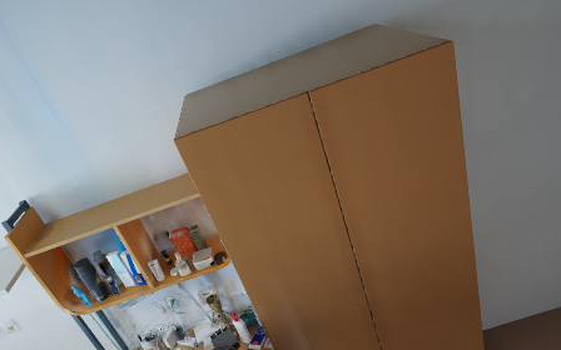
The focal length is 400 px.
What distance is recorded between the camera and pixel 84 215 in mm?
1729

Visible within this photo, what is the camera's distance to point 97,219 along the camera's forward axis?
1.652 meters

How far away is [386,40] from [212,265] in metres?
1.122

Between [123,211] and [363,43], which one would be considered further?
[123,211]

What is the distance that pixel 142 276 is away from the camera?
1.743 metres

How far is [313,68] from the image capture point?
1.375 m

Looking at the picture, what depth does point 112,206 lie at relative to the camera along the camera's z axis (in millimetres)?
1719

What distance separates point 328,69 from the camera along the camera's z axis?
130.1cm

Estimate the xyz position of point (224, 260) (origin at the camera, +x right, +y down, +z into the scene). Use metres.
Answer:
(-0.244, 0.375, 1.739)

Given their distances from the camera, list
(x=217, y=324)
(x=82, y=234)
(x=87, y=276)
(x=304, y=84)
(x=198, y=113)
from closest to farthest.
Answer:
(x=304, y=84)
(x=198, y=113)
(x=82, y=234)
(x=87, y=276)
(x=217, y=324)

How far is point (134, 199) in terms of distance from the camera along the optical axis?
1714mm

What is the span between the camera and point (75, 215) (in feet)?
5.777

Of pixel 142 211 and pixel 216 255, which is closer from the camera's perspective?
pixel 142 211

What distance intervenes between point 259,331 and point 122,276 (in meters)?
0.726

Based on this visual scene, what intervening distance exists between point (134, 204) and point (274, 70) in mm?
801

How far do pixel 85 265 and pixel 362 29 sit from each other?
151.9 centimetres

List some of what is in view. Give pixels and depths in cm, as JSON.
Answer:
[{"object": "black flask", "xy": [88, 278], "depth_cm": 169.1}]

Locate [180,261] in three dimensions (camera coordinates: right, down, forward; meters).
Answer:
(-0.434, 0.379, 1.718)
